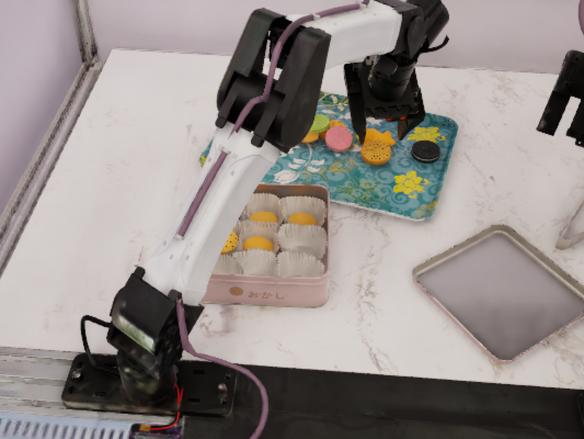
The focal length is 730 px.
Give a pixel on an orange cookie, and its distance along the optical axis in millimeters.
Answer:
[380, 148], 1179 millimeters

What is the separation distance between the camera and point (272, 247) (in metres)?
1.030

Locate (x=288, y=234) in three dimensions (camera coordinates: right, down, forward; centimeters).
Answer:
(-0.5, 2.1, 104.0)

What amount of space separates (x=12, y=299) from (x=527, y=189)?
2.555 ft

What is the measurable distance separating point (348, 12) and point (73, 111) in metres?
0.675

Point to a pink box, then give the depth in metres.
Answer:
[279,286], 0.941 metres

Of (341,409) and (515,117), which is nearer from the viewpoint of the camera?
(341,409)

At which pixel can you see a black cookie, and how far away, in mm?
(420, 150), 1183 mm

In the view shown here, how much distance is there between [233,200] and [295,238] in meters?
0.274

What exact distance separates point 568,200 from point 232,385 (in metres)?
0.608

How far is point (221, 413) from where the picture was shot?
0.836 metres

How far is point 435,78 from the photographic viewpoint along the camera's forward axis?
1.366 meters

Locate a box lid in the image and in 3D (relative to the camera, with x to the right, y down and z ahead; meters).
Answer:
(480, 274), at (0.262, 0.077, 1.014)

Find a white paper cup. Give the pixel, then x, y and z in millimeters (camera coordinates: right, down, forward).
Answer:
(318, 238), at (37, 27, 1032)

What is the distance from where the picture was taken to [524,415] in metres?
0.855

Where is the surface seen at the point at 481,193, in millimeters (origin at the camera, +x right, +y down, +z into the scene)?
(296, -40, 1136)

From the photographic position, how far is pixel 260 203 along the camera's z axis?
108.0cm

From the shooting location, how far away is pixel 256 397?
865 mm

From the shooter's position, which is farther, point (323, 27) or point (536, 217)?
point (536, 217)

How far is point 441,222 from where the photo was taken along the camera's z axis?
108.9 centimetres

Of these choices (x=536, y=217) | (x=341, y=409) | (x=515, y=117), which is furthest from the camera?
(x=515, y=117)

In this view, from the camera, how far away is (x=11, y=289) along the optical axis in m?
0.982
